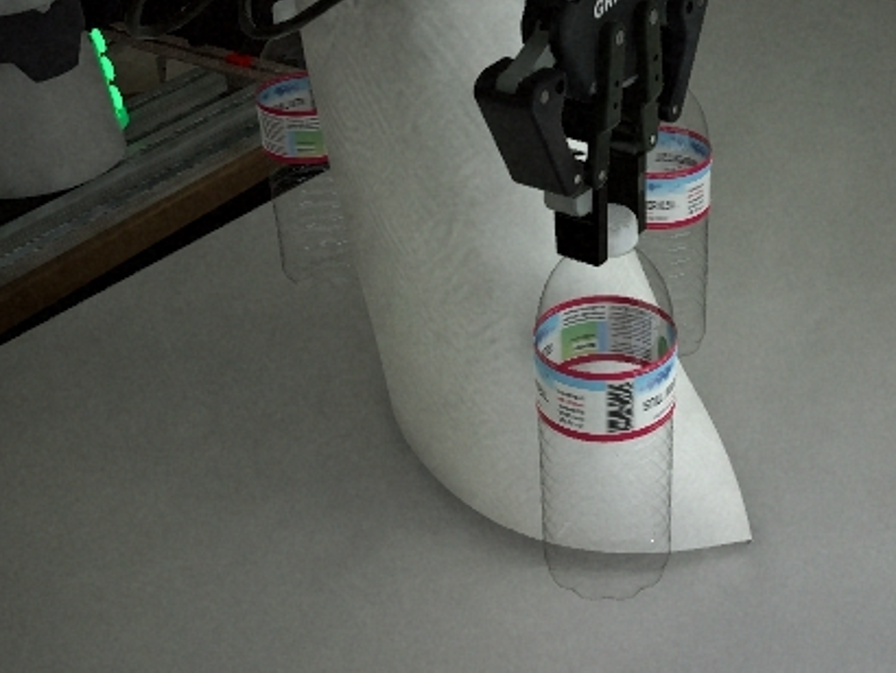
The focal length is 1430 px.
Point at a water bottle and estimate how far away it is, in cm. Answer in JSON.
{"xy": [615, 556], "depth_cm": 66.6}
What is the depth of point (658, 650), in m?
0.690
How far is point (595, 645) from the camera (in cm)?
69.3
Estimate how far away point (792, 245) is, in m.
1.027
